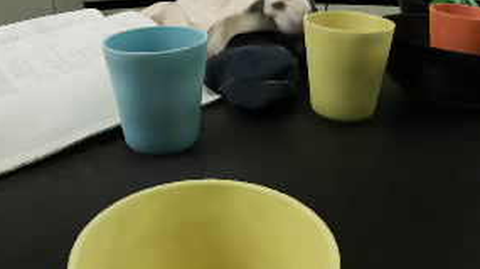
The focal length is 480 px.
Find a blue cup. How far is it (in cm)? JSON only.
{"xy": [149, 83], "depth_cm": 31.7}
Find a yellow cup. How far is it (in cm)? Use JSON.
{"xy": [209, 266], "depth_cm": 17.8}
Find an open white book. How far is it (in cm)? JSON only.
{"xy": [24, 116], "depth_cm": 36.0}
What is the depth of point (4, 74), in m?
0.389
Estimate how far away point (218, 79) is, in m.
0.453
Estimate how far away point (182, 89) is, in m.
0.328
